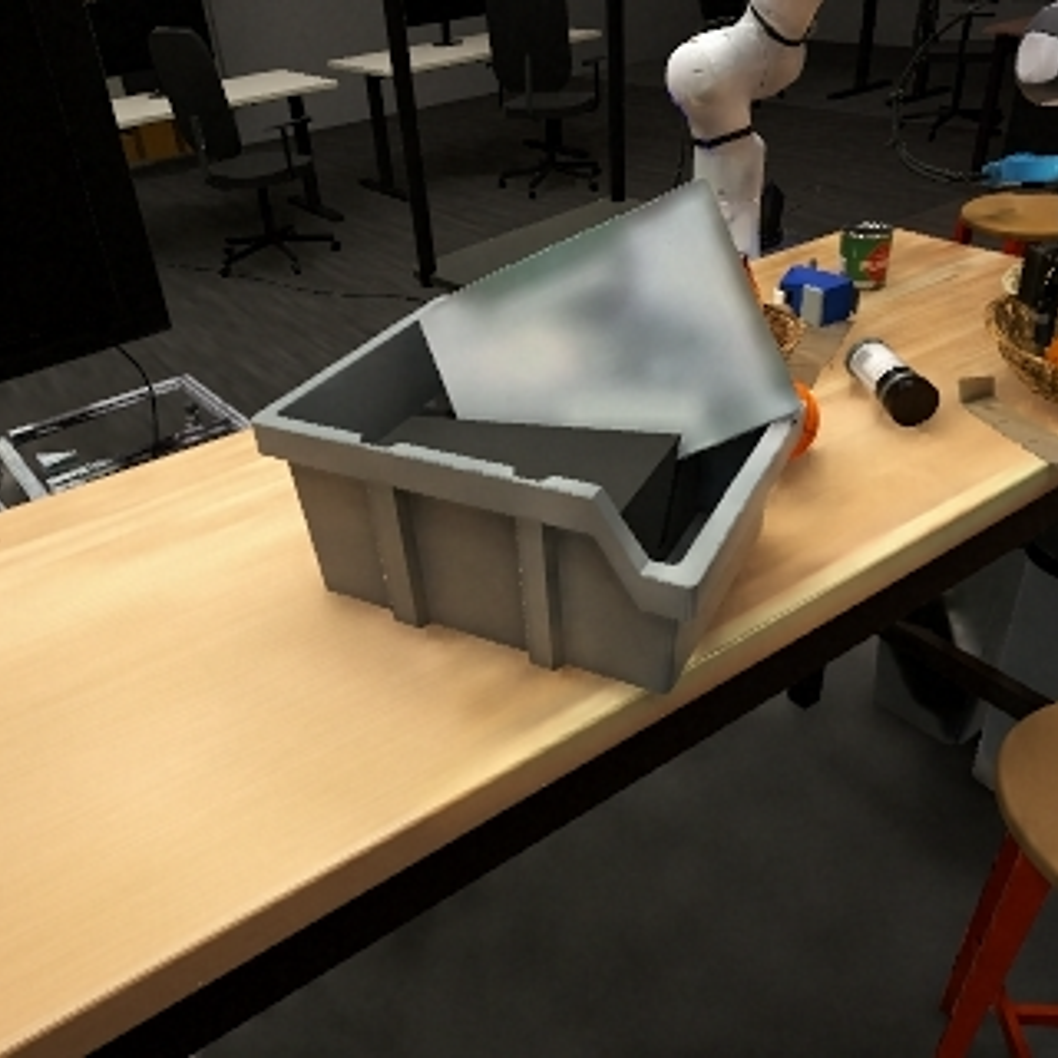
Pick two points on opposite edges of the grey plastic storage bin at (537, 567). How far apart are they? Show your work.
Real size ~ 36.8 cm
Endpoints: (261, 411), (746, 558)
Size in the image = sqrt((746 - 261)**2 + (558 - 411)**2) = 507 px
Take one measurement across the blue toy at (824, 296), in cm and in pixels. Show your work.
Real size ~ 10.2 cm
Endpoints: (780, 279), (855, 309)
Size in the image = sqrt((855 - 780)**2 + (309 - 279)**2) = 81 px
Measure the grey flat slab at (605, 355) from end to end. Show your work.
Real size ~ 26.1 cm
Endpoints: (456, 419), (753, 293)
Size in the image = sqrt((753 - 456)**2 + (419 - 293)**2) = 323 px
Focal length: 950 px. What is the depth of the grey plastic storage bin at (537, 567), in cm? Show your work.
Depth = focal length * real size / size in the image = 950 * 36.8 / 507 = 69.0 cm
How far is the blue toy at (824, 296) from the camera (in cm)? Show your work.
Depth = focal length * real size / size in the image = 950 * 10.2 / 81 = 119.6 cm
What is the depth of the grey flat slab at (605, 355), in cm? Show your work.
Depth = focal length * real size / size in the image = 950 * 26.1 / 323 = 76.8 cm
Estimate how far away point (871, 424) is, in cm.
97.9
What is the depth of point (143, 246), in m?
1.76
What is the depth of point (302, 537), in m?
0.88
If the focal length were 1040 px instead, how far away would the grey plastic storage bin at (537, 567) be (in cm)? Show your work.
Depth = focal length * real size / size in the image = 1040 * 36.8 / 507 = 75.5 cm
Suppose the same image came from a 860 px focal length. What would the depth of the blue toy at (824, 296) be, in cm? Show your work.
Depth = focal length * real size / size in the image = 860 * 10.2 / 81 = 108.3 cm
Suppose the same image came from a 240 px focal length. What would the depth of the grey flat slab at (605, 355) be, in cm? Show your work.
Depth = focal length * real size / size in the image = 240 * 26.1 / 323 = 19.4 cm
